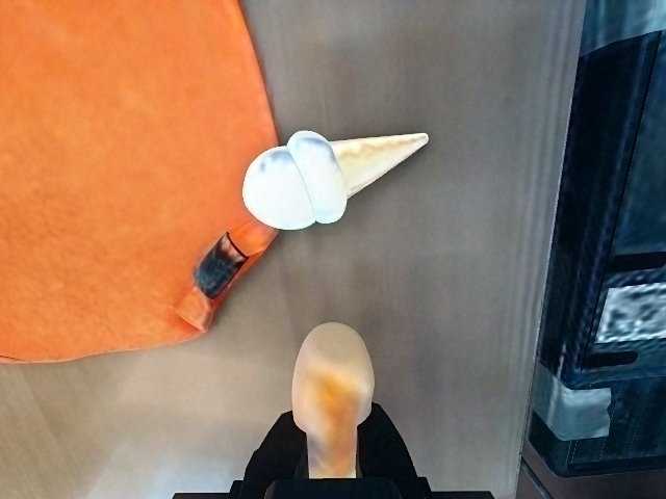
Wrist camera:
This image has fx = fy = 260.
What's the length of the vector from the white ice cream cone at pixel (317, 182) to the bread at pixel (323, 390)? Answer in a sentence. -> The white ice cream cone at pixel (317, 182) and the bread at pixel (323, 390) sit about 78 millimeters from each other.
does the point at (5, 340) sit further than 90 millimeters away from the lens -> yes
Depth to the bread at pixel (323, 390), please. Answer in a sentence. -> In camera coordinates, the bread at pixel (323, 390) has a depth of 94 millimeters.
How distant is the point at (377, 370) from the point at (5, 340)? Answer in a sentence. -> Measured in 3D, the distance from the point at (5, 340) to the point at (377, 370) is 230 millimeters.
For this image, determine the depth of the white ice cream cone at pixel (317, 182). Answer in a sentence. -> From the lens, the white ice cream cone at pixel (317, 182) is about 104 millimeters away.
